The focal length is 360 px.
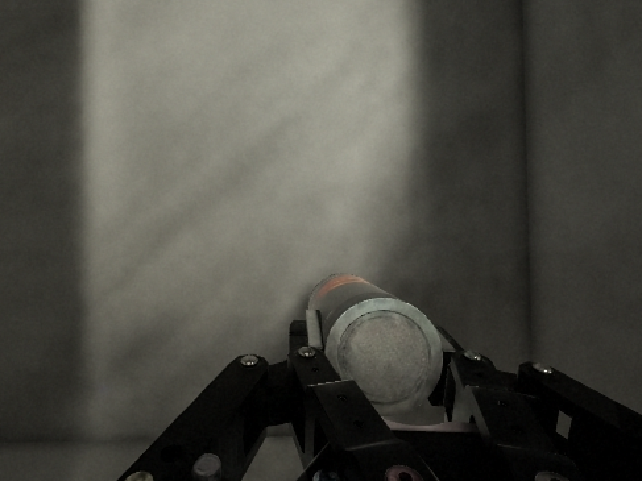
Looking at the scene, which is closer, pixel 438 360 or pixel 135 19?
pixel 438 360

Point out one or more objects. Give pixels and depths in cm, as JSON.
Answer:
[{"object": "dark cylinder", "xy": [340, 290], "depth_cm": 16.0}]

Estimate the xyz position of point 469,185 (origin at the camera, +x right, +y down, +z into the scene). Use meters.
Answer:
(0.099, -0.038, 0.259)

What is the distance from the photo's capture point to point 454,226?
0.257m

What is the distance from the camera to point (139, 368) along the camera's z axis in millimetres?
227

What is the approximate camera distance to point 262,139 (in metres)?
0.239

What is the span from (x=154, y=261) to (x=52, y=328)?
79 mm

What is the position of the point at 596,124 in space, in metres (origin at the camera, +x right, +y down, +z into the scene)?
(0.145, -0.063, 0.212)

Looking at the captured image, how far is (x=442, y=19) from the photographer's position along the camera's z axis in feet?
0.843

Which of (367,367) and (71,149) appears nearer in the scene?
(367,367)

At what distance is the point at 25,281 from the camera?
0.216m

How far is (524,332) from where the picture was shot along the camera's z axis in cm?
26.4

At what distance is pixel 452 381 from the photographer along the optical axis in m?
0.124

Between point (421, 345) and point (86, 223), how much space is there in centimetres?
21.5

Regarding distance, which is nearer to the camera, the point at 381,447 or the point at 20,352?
the point at 381,447

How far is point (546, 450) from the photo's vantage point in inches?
3.17

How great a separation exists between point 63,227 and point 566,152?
31.6cm

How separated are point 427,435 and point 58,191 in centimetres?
24.9
